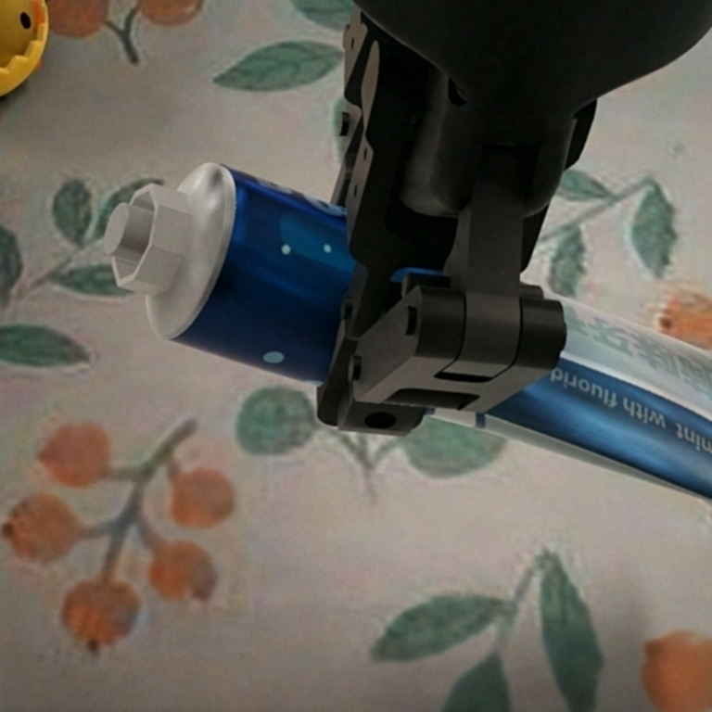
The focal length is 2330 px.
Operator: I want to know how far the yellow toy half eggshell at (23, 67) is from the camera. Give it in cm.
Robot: 66.2 centimetres
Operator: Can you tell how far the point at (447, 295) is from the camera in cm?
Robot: 38.2 centimetres
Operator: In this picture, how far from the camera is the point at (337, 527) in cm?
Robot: 59.7 centimetres
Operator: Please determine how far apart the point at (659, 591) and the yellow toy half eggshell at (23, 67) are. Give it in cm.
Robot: 23.4 centimetres
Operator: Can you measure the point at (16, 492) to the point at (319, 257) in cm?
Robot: 17.0 centimetres
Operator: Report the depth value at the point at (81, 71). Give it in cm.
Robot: 68.5 centimetres
